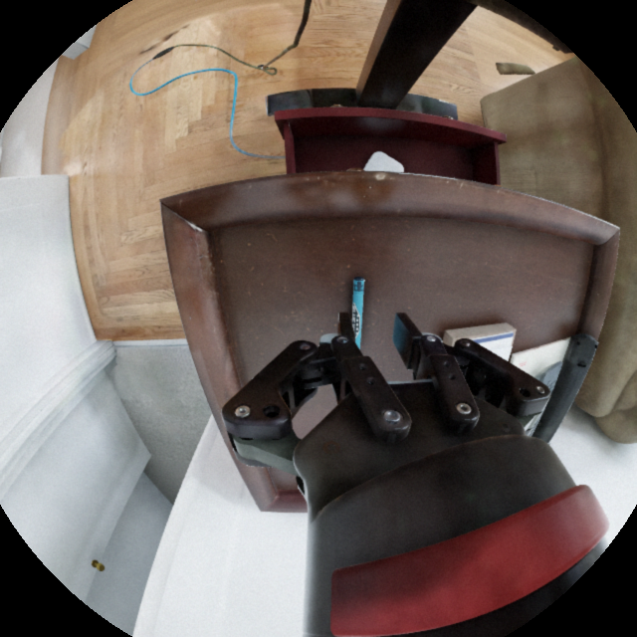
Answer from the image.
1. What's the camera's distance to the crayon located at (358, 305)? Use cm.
Looks like 20.3 centimetres.
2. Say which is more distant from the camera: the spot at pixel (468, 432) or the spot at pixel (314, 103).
The spot at pixel (314, 103), it's more distant.
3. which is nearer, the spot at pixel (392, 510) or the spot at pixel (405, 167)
The spot at pixel (392, 510), by the look of it.
